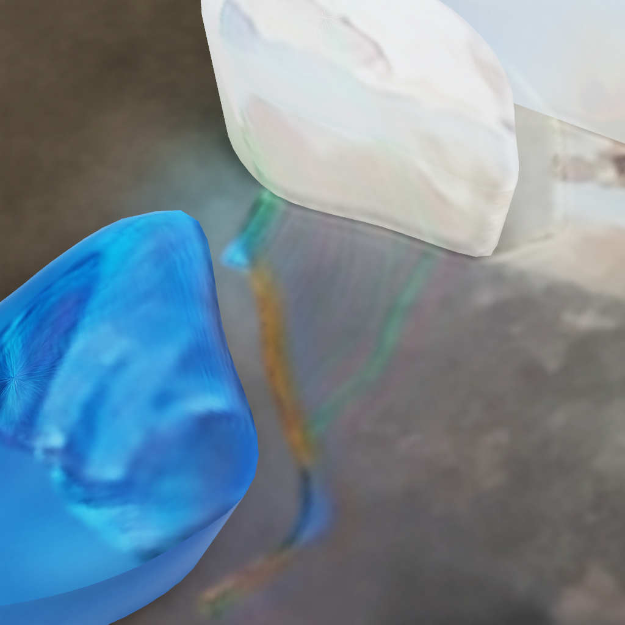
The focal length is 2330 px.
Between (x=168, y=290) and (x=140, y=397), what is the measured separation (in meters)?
0.063

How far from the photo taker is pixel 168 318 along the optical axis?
0.868 metres

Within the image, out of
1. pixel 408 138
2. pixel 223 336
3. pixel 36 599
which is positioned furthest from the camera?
pixel 408 138

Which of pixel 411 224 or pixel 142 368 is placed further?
pixel 411 224

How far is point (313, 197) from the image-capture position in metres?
1.019

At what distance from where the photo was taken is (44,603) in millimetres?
803

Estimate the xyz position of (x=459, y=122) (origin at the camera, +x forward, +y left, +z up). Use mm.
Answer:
(964, -61, 78)

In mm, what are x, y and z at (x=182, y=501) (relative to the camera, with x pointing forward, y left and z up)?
(827, 46, -67)

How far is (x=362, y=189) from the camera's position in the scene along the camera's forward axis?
1.008m

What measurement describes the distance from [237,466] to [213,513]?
21 millimetres

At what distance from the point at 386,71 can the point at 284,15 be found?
0.048m

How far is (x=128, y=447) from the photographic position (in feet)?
2.676

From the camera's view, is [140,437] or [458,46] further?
[458,46]

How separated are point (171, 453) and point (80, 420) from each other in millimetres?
37

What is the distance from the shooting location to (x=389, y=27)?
3.183ft

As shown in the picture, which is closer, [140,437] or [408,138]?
[140,437]

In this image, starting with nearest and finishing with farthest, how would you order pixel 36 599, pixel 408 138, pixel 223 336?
1. pixel 36 599
2. pixel 223 336
3. pixel 408 138

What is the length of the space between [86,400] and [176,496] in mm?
47

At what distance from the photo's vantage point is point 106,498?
2.645 ft

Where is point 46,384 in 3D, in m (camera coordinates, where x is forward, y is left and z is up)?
(0.816, 0.093, -0.025)

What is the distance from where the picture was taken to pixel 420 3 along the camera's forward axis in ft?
3.297

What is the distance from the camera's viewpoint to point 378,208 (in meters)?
1.015

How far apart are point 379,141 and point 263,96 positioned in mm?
52
